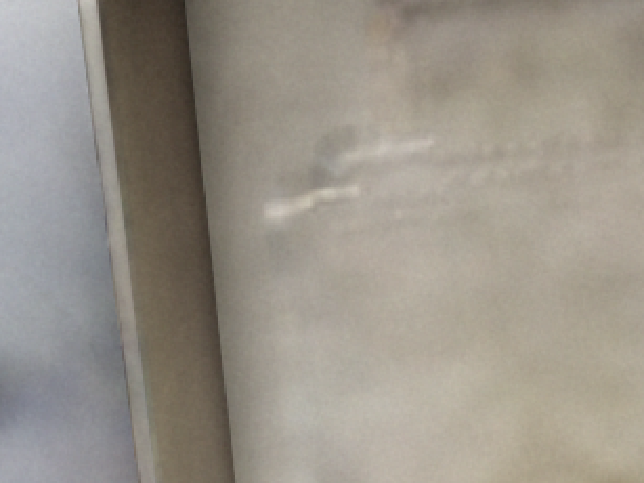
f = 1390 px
Is the camera more than 6 in away from the spot at pixel (152, 263)?
Yes
Is the camera more than 5 in away from the spot at pixel (273, 236)?
Yes
Is the camera more than 23 in away from the spot at pixel (290, 7)?
No
Is the camera more than 7 in away from the spot at pixel (137, 91)?
Yes
